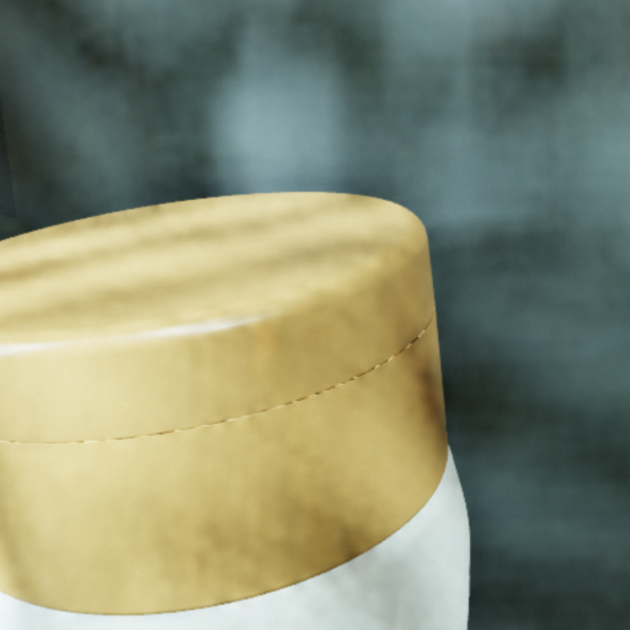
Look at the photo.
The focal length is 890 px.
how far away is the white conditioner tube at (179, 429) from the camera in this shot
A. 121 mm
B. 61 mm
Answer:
B
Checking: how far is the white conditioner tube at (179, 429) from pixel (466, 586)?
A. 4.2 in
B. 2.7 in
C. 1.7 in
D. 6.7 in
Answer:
C
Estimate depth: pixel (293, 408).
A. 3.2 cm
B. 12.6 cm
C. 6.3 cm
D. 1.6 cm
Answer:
C
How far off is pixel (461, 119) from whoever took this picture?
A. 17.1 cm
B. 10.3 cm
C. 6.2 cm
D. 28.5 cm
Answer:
B
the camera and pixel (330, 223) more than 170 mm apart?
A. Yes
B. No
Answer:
B
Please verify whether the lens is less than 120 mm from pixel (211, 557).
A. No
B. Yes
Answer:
B
